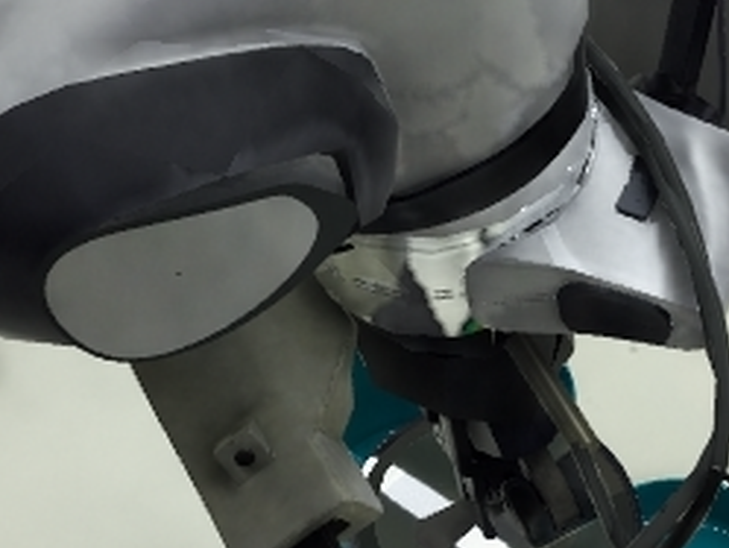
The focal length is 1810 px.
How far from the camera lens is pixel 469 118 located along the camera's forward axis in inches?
16.96

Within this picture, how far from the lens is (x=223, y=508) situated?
1.596 feet

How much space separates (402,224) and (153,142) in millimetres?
92

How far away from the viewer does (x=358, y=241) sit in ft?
1.558

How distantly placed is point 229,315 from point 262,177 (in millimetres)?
36

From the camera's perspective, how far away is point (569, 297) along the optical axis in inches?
18.90

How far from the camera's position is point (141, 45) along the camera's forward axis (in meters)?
0.388

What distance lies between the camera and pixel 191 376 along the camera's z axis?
1.673 feet

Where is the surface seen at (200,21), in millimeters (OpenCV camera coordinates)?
(-34, -53, 388)

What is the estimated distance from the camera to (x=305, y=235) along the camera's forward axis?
41.1 centimetres

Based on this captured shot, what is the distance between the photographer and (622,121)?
0.493 metres

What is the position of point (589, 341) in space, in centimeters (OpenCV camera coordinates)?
(11.7, 3.5, 93.5)

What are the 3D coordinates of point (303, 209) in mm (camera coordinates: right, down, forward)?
(-13, -14, 403)

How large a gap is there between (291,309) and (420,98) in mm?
113

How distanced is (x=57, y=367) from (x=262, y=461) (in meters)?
0.444

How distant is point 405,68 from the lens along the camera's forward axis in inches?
16.26
